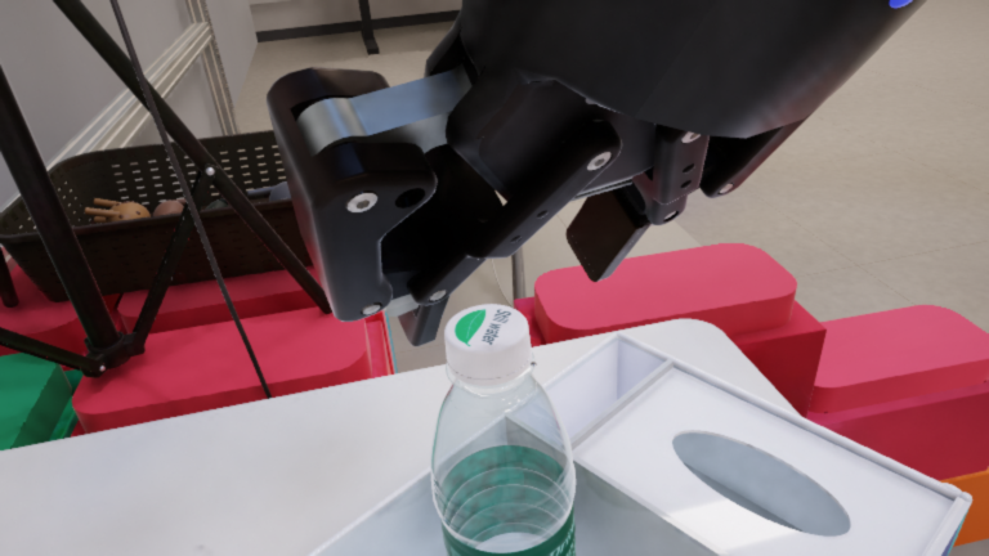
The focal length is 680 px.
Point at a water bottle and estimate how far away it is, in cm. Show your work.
Position in the image: (484, 447)
Endpoints: (430, 453), (571, 453)
Apparent span = 571 − 430 = 141 px
Physical span ≈ 5.8 cm
Depth = focal length × physical span / apparent span = 680 × 5.8 / 141 = 28.0 cm
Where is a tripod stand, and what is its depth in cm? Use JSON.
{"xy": [37, 191], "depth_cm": 55.2}
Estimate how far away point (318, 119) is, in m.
0.117
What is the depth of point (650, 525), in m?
0.318
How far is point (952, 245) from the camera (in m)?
1.713
